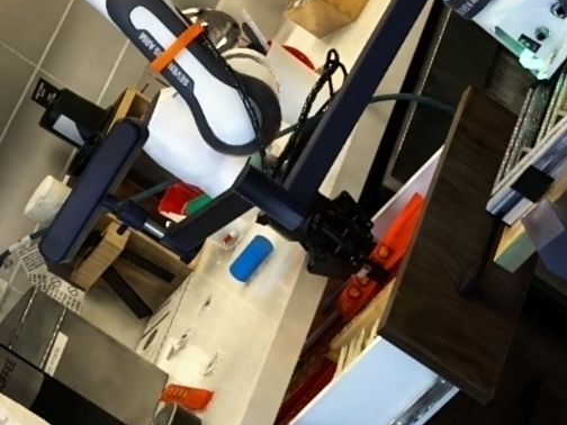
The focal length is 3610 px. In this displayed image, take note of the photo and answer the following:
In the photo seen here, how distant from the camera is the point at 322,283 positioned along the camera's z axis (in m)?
4.429

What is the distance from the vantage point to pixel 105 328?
5.031m

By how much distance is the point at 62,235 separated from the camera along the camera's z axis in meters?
3.768

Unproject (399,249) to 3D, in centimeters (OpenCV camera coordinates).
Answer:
(14.1, 4.4, 438.6)

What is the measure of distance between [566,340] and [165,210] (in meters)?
0.583

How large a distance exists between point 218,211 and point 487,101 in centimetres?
80.2

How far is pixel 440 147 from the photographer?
4621mm

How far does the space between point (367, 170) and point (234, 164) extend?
11.64 inches

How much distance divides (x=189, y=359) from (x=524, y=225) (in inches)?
31.33

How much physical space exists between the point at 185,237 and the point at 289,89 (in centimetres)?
110.7

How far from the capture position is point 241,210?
3639 mm

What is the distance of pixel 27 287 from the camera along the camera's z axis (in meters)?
5.032

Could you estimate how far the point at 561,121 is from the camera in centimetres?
406.1

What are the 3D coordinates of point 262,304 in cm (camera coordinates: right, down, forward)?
(-2.6, 11.4, 449.2)

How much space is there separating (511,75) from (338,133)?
119.0cm

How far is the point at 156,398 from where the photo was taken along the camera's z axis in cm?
469.7

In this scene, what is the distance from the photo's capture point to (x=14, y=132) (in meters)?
5.189

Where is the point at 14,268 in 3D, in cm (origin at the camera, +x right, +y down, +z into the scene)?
(-37.0, 7.7, 495.2)
